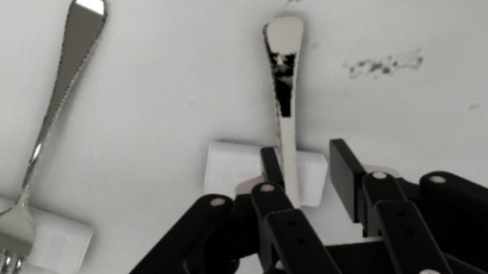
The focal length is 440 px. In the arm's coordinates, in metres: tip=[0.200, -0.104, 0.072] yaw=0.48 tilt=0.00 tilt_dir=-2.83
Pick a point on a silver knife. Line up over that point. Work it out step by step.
Silver knife: pixel (285, 55)
Where the gripper would land: (287, 130)
Offset right in the image ~ 0.001 m
Offset up in the image ~ 0.042 m
Image right, in the arm's axes = (cos(yaw), sin(yaw)) = (cos(0.48), sin(0.48)) = (0.887, 0.462)
Image up, in the arm's axes = (-sin(yaw), cos(yaw)) = (-0.462, 0.887)
Move = offset right * image right + offset up * image up = 0.001 * (0.887, 0.462) + 0.042 * (-0.462, 0.887) = (-0.019, 0.038) m
Target = tip + move = (0.200, -0.104) + (-0.019, 0.038) = (0.181, -0.066) m
Length of the move = sqrt((-0.019)**2 + 0.038**2) = 0.042 m
Lined up before moving (within 0.02 m)? 0.042 >= 0.02, so no
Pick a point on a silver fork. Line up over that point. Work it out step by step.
Silver fork: pixel (21, 232)
Where the gripper would land: (287, 130)
Offset right in the image ~ -0.161 m
Offset up in the image ~ -0.050 m
Image right, in the arm's axes = (cos(yaw), sin(yaw)) = (cos(0.48), sin(0.48)) = (0.887, 0.462)
Image up, in the arm's axes = (-sin(yaw), cos(yaw)) = (-0.462, 0.887)
Move = offset right * image right + offset up * image up = -0.161 * (0.887, 0.462) + (-0.050) * (-0.462, 0.887) = (-0.120, -0.119) m
Target = tip + move = (0.200, -0.104) + (-0.120, -0.119) = (0.080, -0.223) m
Length of the move = sqrt((-0.120)**2 + (-0.119)**2) = 0.169 m
Lined up before moving (within 0.02 m)? 0.169 >= 0.02, so no
